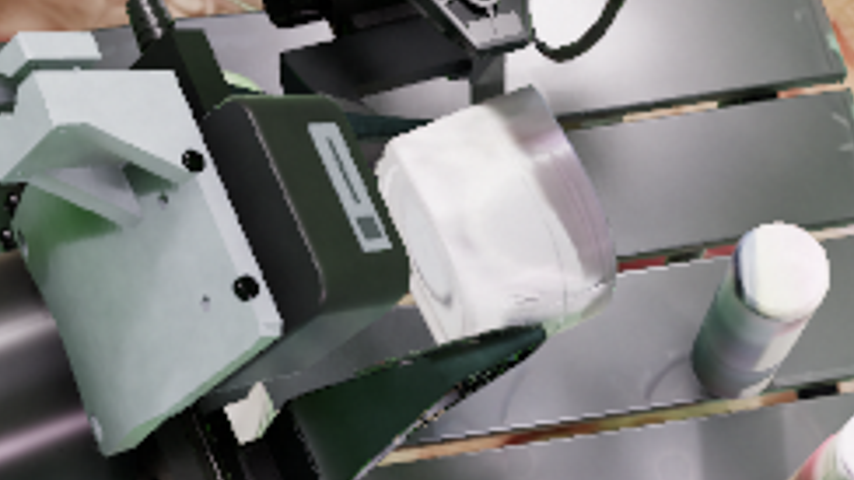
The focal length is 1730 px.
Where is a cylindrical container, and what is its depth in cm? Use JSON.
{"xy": [726, 341], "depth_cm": 62.5}
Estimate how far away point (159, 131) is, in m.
0.291
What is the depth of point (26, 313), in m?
0.341
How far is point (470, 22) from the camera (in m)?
0.391
